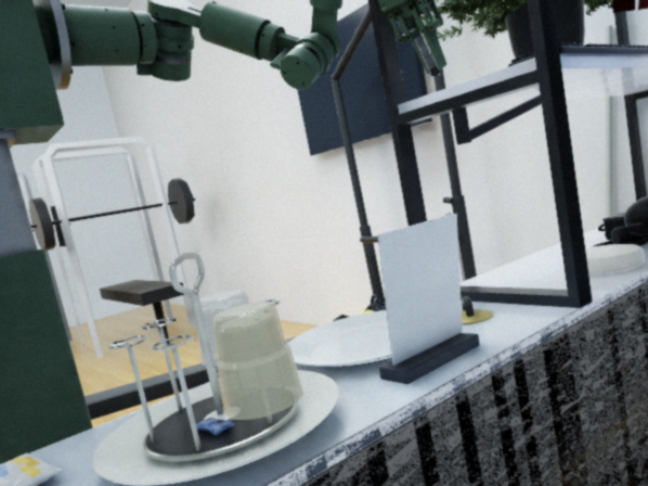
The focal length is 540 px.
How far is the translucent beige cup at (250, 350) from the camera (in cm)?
56.8
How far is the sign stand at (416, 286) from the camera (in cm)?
72.0
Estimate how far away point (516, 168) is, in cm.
218.0
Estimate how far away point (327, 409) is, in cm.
59.3
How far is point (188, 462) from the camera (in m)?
0.556
